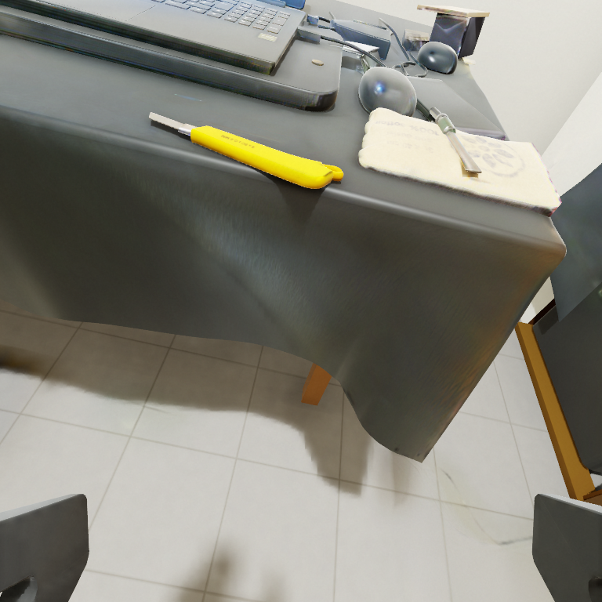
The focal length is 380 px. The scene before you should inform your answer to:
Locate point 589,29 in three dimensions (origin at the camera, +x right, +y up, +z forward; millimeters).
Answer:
(924, 871, 1205)

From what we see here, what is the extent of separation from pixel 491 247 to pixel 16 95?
396 millimetres

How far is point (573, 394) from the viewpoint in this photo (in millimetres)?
1099

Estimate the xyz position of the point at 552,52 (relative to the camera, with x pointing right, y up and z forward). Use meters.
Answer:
(0.843, 0.835, 1.260)

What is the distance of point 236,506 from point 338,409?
13.82 inches

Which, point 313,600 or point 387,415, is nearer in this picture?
point 387,415

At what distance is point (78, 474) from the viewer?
808mm

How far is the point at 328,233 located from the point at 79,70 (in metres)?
0.27

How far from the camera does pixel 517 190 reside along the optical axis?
0.33m

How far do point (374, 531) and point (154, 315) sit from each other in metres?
0.71

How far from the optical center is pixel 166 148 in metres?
0.29

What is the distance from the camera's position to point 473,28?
596 mm

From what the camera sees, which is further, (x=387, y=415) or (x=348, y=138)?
(x=387, y=415)

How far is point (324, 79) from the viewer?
1.281 feet

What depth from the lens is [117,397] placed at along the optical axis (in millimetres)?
930

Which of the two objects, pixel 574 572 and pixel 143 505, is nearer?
pixel 574 572

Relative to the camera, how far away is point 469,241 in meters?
0.31
